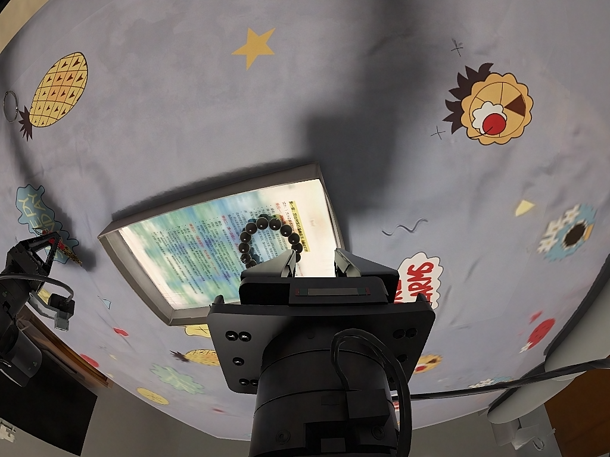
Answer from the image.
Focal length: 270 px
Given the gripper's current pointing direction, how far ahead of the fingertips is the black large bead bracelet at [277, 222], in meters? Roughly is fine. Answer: 0.09 m
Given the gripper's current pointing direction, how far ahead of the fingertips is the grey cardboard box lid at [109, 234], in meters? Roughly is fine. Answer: 0.09 m
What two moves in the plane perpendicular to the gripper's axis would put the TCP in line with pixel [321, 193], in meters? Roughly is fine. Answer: 0.01 m to the right, 0.02 m up
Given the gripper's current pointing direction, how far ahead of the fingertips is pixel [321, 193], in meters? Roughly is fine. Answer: 0.10 m
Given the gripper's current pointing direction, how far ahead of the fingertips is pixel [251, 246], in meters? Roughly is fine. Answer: 0.11 m
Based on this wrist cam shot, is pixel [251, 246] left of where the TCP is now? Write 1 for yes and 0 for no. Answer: 1
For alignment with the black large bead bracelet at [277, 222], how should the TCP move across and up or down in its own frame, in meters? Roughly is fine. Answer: 0.04 m to the left, 0.01 m down
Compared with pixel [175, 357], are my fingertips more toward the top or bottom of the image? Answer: top
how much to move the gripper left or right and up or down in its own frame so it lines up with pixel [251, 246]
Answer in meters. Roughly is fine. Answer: 0.07 m to the left, 0.05 m down
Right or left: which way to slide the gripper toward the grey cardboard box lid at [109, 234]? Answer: left
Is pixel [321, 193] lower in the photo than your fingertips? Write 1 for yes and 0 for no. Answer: 0
